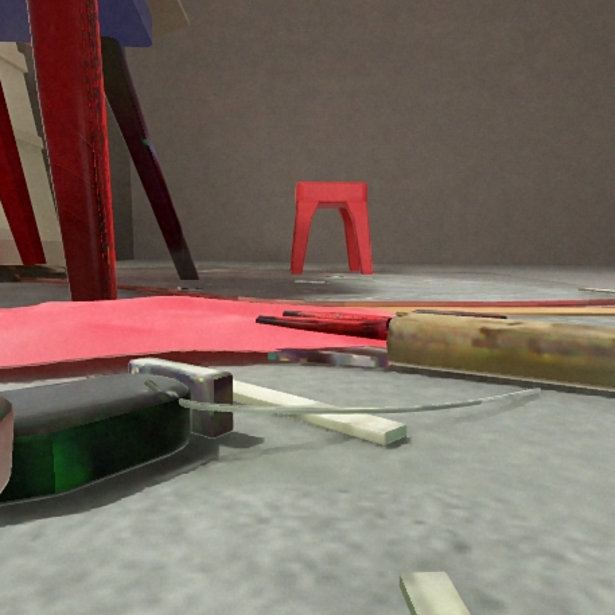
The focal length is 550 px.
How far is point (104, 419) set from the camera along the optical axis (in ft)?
0.506

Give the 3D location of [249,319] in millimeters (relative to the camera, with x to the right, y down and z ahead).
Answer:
(-47, 10, 448)

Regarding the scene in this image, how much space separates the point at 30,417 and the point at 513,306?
623 mm

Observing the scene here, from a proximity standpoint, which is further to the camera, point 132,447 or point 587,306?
point 587,306

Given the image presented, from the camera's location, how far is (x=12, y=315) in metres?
0.452

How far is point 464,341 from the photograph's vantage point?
0.293 m

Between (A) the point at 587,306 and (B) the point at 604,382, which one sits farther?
(A) the point at 587,306

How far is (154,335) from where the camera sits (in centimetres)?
37.0

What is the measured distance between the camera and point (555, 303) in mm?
696

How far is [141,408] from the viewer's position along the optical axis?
16.5 cm

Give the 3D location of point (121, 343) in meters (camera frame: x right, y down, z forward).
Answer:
(-0.115, 0.023, 0.338)

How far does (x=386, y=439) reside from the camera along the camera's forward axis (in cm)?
19.2

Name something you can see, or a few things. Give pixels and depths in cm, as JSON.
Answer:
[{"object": "red plastic stool", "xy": [318, 198], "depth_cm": 163.4}, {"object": "red handle", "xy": [365, 329], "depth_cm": 40.1}]

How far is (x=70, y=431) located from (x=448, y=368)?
0.211 meters

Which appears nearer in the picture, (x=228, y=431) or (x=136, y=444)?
(x=136, y=444)

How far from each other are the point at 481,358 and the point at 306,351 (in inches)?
3.93

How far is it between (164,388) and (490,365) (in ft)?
0.590

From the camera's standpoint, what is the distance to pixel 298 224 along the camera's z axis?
63.63 inches
